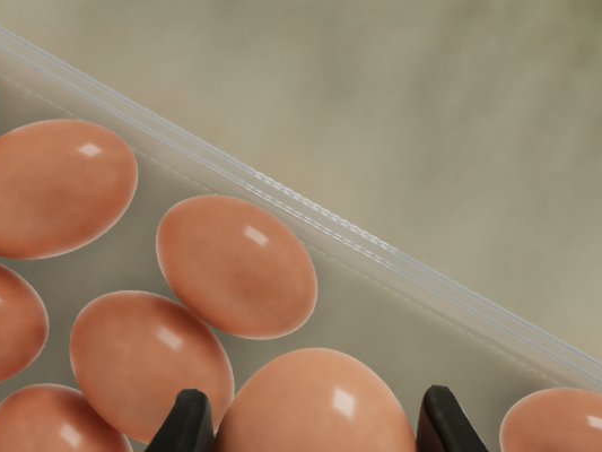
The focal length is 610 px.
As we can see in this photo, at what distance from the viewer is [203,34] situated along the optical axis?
22.9 cm

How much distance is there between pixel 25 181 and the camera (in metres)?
0.180

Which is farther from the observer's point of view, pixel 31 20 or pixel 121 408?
pixel 31 20

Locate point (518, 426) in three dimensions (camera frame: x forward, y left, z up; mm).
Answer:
(205, -73, -68)

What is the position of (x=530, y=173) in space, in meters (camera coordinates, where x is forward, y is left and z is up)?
(0.236, -0.089, 0.020)

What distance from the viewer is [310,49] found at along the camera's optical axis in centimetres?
23.1

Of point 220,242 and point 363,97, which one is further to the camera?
point 363,97

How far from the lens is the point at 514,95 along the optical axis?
0.235 metres

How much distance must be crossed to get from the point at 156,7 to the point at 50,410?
14.5 cm

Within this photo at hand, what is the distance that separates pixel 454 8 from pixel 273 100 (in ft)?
0.257

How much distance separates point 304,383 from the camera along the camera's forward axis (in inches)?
4.25

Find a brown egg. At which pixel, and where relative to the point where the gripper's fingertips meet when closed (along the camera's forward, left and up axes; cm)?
(17,203), offset (5.3, 8.6, 4.8)

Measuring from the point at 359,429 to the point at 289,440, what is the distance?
1.2 cm

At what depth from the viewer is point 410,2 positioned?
9.18 inches

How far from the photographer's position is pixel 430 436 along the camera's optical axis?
0.370 feet

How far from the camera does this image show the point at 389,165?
233mm

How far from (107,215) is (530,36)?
17.0cm
